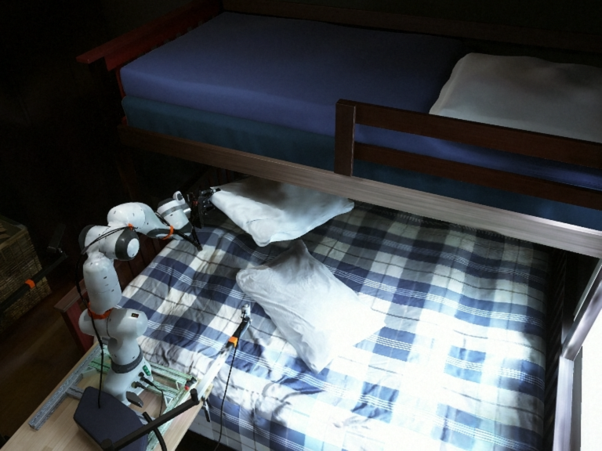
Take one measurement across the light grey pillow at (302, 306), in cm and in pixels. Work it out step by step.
Real size ≈ 36.8 cm
Edges: (277, 328), (336, 278)
Size in the image = √((336 − 277)² + (328 − 278)²) = 77 px
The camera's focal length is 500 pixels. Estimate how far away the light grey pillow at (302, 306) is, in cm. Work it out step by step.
Distance from the camera = focal length × real size / size in the image = 500 × 36.8 / 77 = 239.0 cm
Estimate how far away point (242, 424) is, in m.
2.16
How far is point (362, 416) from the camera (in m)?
2.03
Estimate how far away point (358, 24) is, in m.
2.53
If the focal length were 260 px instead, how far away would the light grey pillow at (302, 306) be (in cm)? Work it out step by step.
Distance from the camera = focal length × real size / size in the image = 260 × 36.8 / 77 = 124.3 cm
